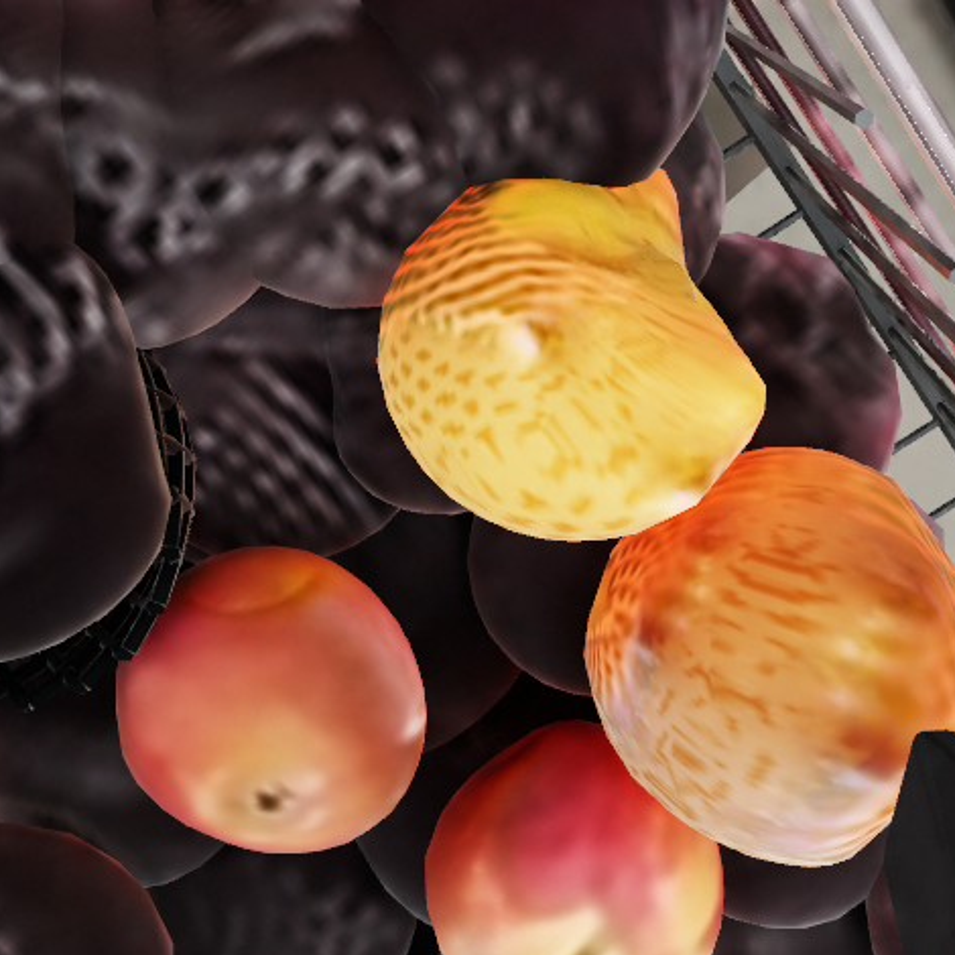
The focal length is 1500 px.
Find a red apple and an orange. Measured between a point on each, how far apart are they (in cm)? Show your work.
Red apple: pixel (281, 639), depth ~ 33.3 cm
Orange: pixel (606, 425), depth ~ 27.5 cm
Offset in the image plane ~ 7.8 cm
Depth offset = 33.3 - 27.5 = 5.8 cm
Straight-line distance = sqrt(offset in the image plane**2 + depth offset**2) = sqrt(7.8**2 + 5.8**2) = 9.7 cm
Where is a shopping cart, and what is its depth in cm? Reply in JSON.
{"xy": [738, 135], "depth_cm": 75.7}
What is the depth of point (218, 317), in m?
0.334
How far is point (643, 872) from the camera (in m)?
0.345
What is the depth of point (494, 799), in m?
0.358
